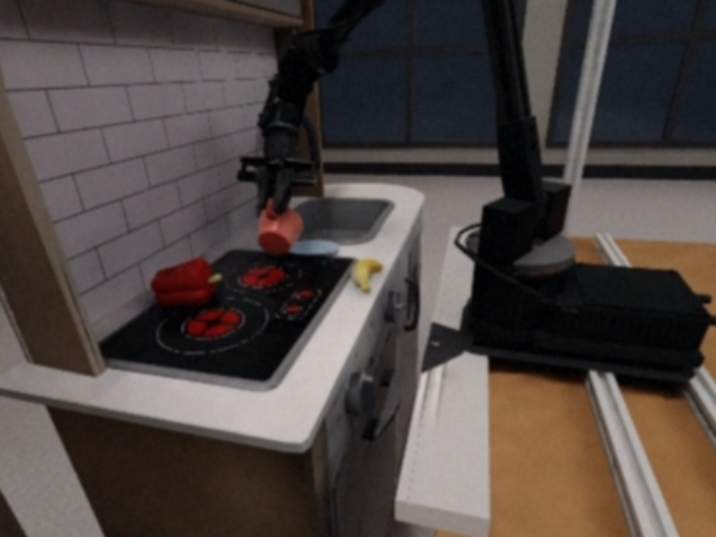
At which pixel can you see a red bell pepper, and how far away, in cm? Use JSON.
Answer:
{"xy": [165, 285], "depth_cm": 45.2}

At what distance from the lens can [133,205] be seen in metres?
0.493

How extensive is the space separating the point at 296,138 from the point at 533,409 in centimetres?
41.7

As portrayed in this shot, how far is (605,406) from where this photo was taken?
14.03 inches

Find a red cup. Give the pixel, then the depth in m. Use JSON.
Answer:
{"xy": [271, 227], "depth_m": 0.541}

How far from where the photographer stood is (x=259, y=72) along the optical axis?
0.755 metres

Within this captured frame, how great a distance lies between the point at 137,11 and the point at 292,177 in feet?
0.779

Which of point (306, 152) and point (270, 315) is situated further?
point (306, 152)

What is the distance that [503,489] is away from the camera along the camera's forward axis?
30.8 cm

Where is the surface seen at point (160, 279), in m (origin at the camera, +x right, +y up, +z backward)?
(-0.208, -0.013, -0.453)

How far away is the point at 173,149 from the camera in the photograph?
55.3cm

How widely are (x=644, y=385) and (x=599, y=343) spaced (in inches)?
2.68

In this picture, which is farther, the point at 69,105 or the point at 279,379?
the point at 69,105

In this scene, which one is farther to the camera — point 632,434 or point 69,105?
point 69,105

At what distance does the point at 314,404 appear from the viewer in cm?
32.5

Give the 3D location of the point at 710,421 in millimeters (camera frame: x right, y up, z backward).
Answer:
(277, -122, -345)

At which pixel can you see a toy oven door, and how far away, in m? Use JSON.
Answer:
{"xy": [367, 478], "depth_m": 0.508}

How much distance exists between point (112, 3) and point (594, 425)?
0.605 m

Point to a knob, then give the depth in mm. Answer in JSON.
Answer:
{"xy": [358, 382], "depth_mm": 387}

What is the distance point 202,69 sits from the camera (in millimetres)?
604

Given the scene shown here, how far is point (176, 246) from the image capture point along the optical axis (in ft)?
1.864
